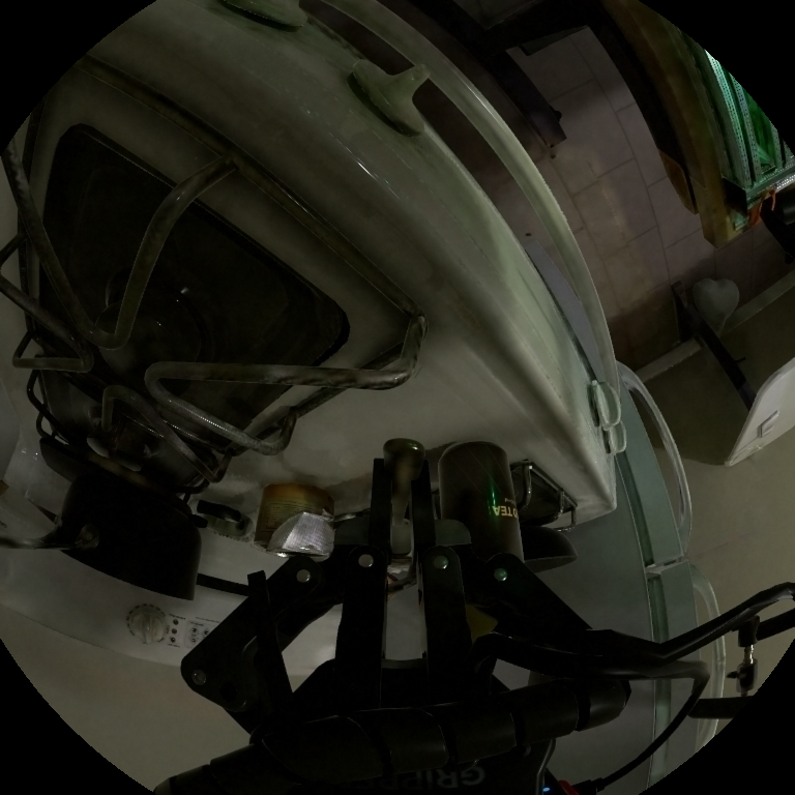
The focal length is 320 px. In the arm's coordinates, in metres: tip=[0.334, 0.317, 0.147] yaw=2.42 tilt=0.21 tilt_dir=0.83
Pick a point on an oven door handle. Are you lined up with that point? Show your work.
Oven door handle: at (450, 81)
Spot straight below the gripper: (401, 359)
Gap right in the picture ≈ 0.033 m
Gap up in the picture ≈ 0.141 m
Picture right, in the arm's axes = (cos(yaw), sin(yaw)) = (cos(2.42), sin(2.42)) = (-0.751, 0.661)
Picture up, in the arm's axes = (-sin(yaw), cos(yaw)) = (-0.661, -0.751)
Move = gap right × picture right + gap up × picture up = 0.033 × (-0.751, 0.661) + 0.141 × (-0.661, -0.751) = (-0.118, -0.084) m
Goal = tip + move = (0.334, 0.317) + (-0.118, -0.084) = (0.216, 0.233) m
Length of the move = √((-0.118)² + (-0.084)²) = 0.145 m
Lined up (within 0.02 m)? 0.145 ≥ 0.02, so no
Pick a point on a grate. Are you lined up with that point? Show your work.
Grate: at (41, 407)
Spot straight below the gripper: (401, 359)
Gap right in the picture ≈ -0.309 m
Gap up in the picture ≈ -0.004 m
Picture right, in the arm's axes = (cos(yaw), sin(yaw)) = (cos(2.42), sin(2.42)) = (-0.751, 0.661)
Picture up, in the arm's axes = (-sin(yaw), cos(yaw)) = (-0.661, -0.751)
Move = gap right × picture right + gap up × picture up = -0.309 × (-0.751, 0.661) + (-0.004) × (-0.661, -0.751) = (0.235, -0.201) m
Goal = tip + move = (0.334, 0.317) + (0.235, -0.201) = (0.569, 0.116) m
Length of the move = √(0.235² + (-0.201)²) = 0.309 m
Lined up (within 0.02 m)? 0.309 ≥ 0.02, so no
